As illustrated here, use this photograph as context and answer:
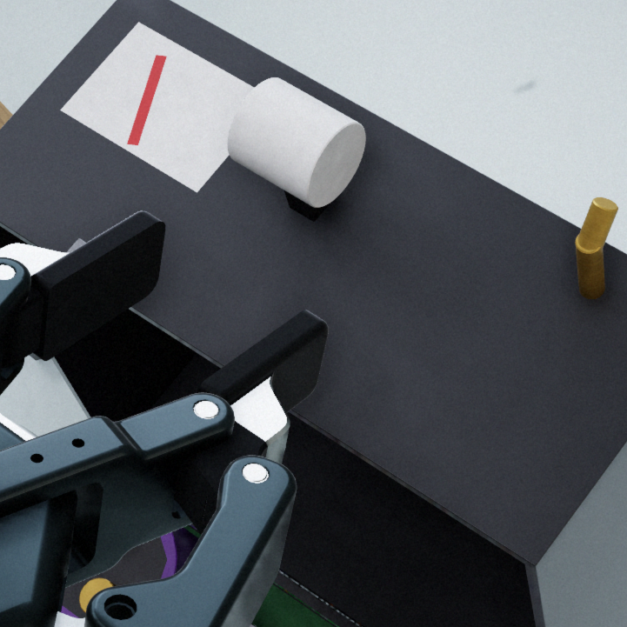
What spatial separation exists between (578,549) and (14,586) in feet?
0.497

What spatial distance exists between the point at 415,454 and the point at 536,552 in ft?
0.119

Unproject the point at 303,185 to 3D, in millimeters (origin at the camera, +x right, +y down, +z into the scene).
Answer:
(-2, -29, 451)

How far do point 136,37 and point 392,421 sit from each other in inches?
5.15

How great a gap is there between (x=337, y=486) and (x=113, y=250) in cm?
21.1

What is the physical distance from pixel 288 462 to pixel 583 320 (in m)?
0.196

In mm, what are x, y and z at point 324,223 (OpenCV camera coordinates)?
(3, -22, 481)

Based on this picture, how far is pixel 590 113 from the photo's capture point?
700 millimetres

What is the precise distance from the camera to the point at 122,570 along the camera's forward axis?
0.611 metres

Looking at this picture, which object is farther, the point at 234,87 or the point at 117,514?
the point at 234,87

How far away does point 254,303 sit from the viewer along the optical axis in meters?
0.473

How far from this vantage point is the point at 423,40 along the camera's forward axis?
0.727 meters

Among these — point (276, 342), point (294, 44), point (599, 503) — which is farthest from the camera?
point (294, 44)

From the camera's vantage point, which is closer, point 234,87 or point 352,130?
point 352,130

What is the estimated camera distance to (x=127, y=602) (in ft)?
1.172

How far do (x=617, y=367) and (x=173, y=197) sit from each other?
0.388ft

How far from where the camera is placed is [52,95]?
51.1 centimetres

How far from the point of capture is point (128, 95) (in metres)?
0.507

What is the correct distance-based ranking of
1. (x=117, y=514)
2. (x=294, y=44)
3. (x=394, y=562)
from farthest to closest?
(x=294, y=44) > (x=394, y=562) > (x=117, y=514)

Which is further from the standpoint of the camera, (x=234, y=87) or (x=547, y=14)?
(x=547, y=14)

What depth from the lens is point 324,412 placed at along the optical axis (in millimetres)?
457

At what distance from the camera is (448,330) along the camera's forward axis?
462mm

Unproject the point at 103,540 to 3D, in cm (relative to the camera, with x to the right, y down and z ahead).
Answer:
(-4.1, 4.5, 39.2)
